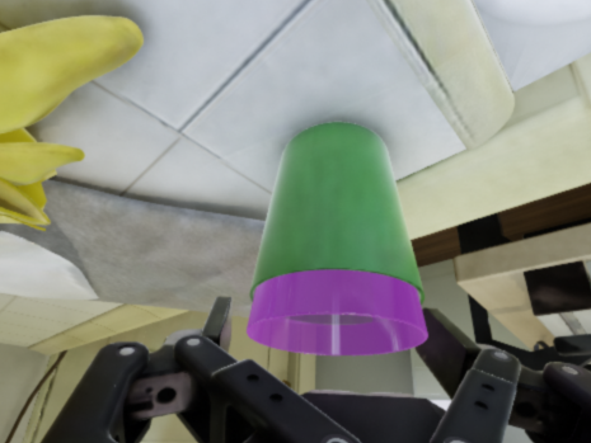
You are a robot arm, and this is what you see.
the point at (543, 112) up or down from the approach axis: up
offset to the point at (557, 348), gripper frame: 23 centimetres right / 9 centimetres down / 11 centimetres forward
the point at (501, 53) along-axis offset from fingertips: 2 centimetres
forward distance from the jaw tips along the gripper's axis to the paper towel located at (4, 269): 11 centimetres
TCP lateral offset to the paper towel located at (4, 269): 23 centimetres left
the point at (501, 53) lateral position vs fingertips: 8 centimetres right
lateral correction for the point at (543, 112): right
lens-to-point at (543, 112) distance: 16 centimetres
